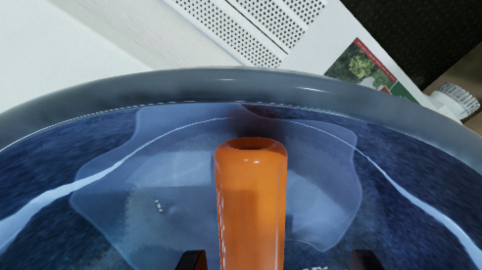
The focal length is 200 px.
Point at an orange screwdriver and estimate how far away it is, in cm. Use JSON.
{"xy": [245, 254], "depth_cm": 7.9}
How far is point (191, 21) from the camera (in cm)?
22.7
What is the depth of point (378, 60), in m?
0.245
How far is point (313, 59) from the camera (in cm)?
24.6
